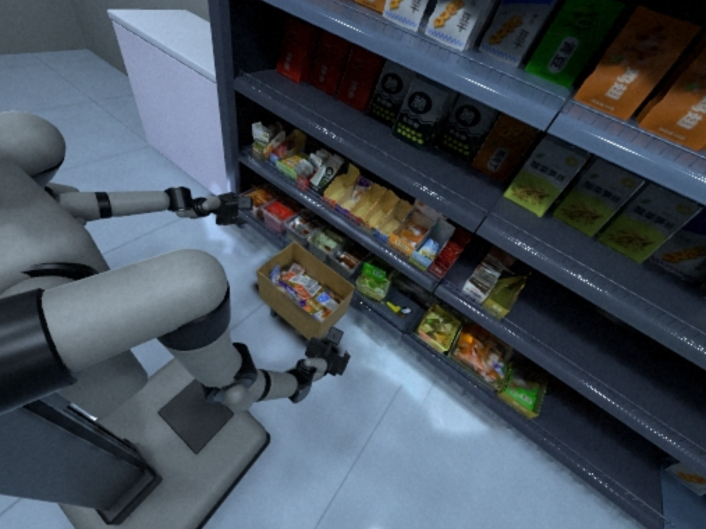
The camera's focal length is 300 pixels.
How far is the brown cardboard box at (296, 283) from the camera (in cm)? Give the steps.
Physical span ≈ 41.8 cm
Edges: (269, 260), (339, 320)
Span in pixels = sqrt((339 - 269)^2 + (320 - 260)^2) = 92 px
Distance = focal length * physical span / span in pixels = 300 * 41.8 / 92 = 136.3 cm
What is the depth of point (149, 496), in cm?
88.7
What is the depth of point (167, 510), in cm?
87.6
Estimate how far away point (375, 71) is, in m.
1.28
